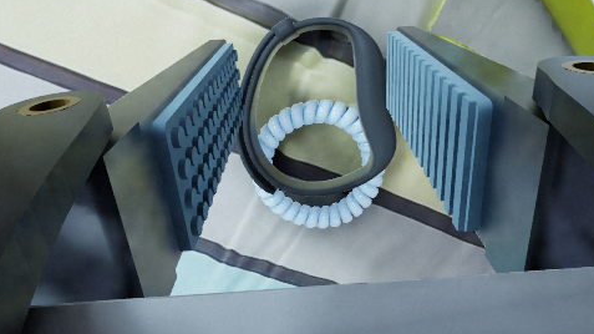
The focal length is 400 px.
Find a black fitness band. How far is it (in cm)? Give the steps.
Position in the image: (381, 150)
Edges: (314, 196), (319, 17)
Apparent size = sqrt((319 - 314)^2 + (196 - 17)^2) = 179 px
True size: about 6.2 cm
Depth = focal length * true size / apparent size = 400 * 6.2 / 179 = 13.9 cm
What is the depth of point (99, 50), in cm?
15.5
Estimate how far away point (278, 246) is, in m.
0.184
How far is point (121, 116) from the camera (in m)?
0.056
